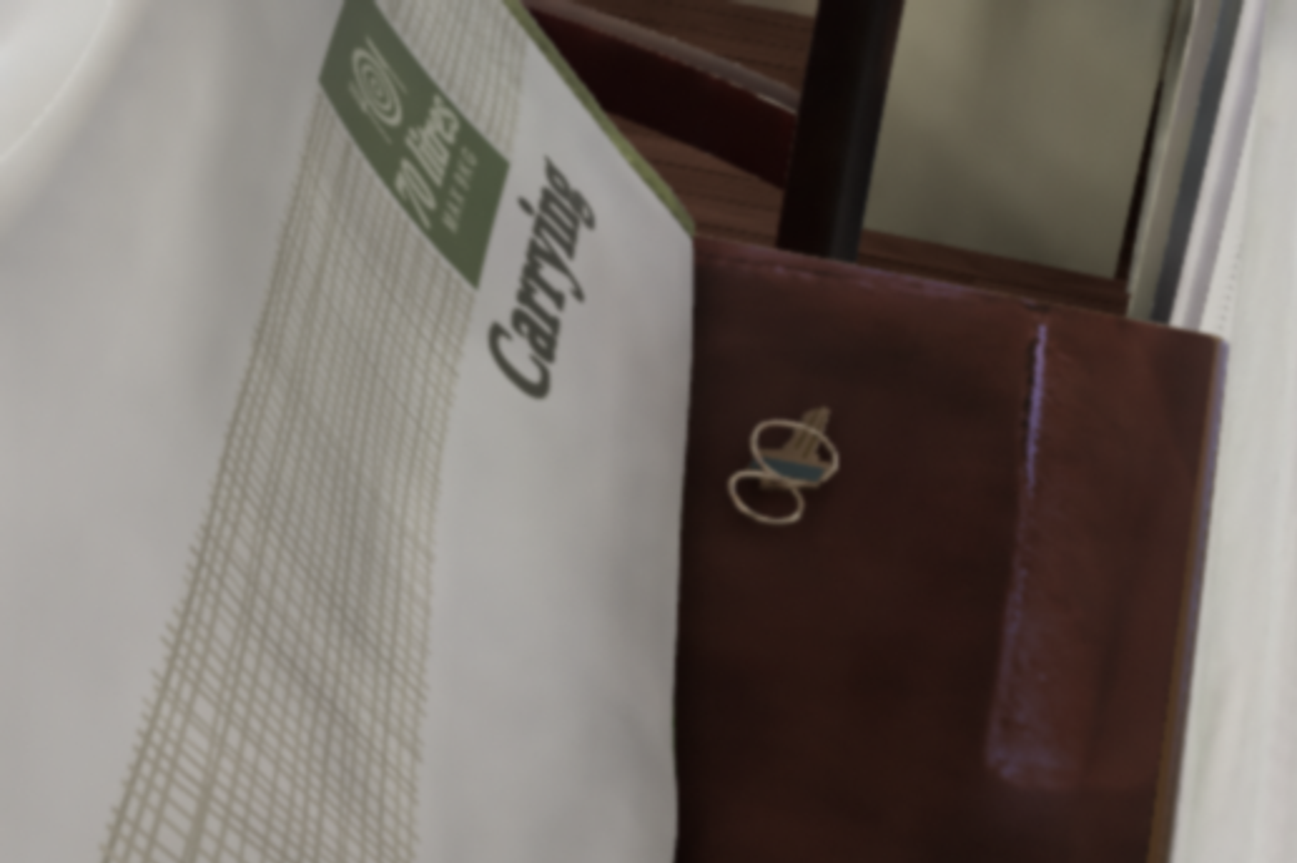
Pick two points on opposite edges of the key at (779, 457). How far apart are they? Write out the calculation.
Actual size ≈ 2.5 cm
Edges: (750, 443), (826, 481)
Size in pixels = √((826 - 750)² + (481 - 443)²) = 85 px
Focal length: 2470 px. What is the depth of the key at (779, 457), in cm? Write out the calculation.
Distance from the camera = focal length · actual size / size in pixels = 2470 · 2.5 / 85 = 72.6 cm
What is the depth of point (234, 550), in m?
0.466
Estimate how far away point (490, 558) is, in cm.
58.3
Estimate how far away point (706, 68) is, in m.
1.289
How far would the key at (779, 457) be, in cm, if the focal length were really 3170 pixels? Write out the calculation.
Distance from the camera = focal length · actual size / size in pixels = 3170 · 2.5 / 85 = 93.2 cm
